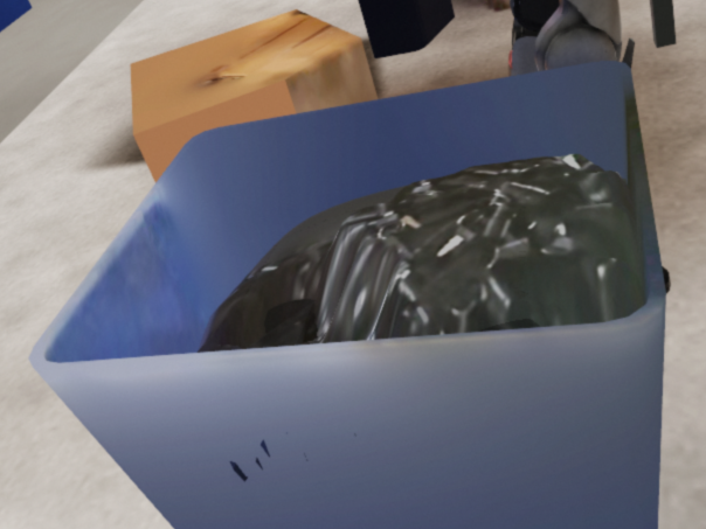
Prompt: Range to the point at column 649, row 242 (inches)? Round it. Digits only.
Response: 25

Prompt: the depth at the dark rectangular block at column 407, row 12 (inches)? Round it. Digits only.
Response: 86

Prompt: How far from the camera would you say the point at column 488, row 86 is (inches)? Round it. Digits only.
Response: 38

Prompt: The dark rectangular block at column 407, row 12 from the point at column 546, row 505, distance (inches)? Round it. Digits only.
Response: 67

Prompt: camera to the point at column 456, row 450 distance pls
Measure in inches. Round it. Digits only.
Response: 27

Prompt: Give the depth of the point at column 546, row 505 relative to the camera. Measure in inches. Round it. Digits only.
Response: 28

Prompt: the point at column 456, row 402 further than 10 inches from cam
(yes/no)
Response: yes

